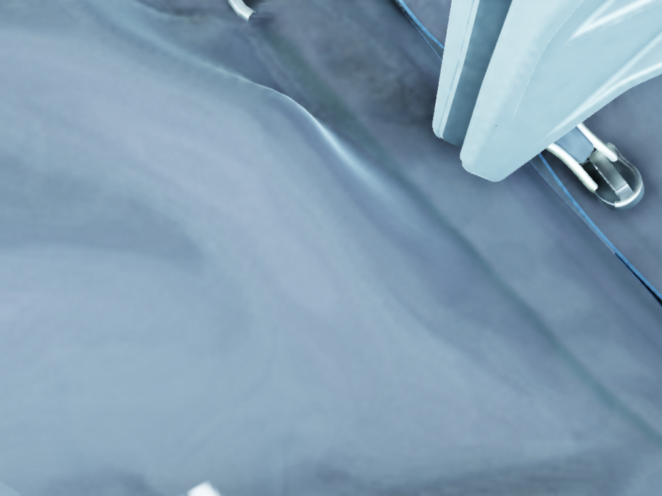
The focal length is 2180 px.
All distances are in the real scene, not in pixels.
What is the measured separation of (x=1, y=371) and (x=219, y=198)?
4.7 centimetres

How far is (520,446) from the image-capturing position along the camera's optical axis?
33.8cm

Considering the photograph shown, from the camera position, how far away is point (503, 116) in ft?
1.152

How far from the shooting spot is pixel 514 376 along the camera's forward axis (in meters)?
0.344

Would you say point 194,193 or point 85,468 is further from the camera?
point 194,193

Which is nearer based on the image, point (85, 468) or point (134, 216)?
point (85, 468)

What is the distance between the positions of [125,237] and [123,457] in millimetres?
40

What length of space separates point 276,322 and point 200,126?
0.126 feet

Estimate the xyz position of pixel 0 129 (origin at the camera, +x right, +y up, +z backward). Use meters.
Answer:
(-0.057, 0.020, -0.373)

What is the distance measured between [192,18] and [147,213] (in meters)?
0.052

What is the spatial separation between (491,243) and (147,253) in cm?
5.8

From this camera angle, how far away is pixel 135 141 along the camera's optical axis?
1.211 ft

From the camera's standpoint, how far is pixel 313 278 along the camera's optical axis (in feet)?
1.159

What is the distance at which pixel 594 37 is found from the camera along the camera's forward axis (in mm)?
347

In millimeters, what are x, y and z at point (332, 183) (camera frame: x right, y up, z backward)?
(0, 11, -362)

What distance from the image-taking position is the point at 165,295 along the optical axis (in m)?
0.352

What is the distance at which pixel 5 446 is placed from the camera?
33.9 centimetres

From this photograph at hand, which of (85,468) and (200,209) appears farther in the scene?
(200,209)

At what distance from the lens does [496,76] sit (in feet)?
1.132

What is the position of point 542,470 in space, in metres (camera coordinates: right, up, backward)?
(0.032, -0.034, -0.335)

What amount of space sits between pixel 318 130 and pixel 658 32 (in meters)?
0.059
